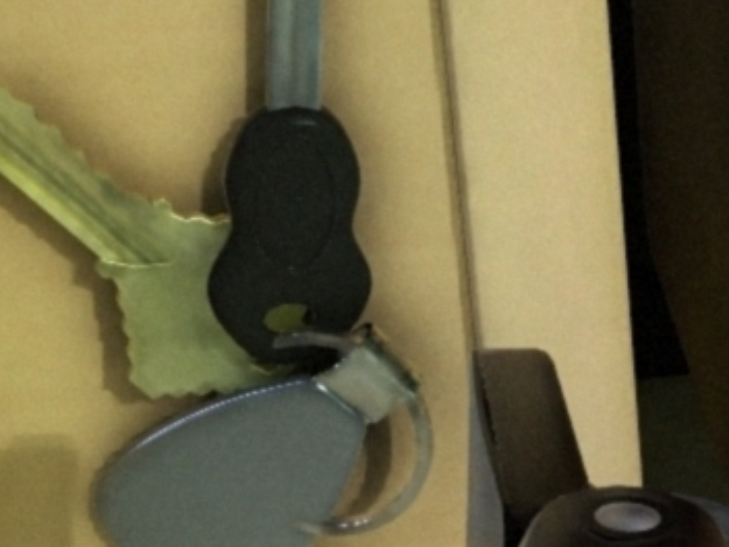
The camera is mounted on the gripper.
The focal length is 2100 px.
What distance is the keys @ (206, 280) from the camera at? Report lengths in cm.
25.0
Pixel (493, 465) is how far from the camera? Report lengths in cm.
14.6
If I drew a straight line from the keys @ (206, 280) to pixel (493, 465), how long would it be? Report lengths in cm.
10.9
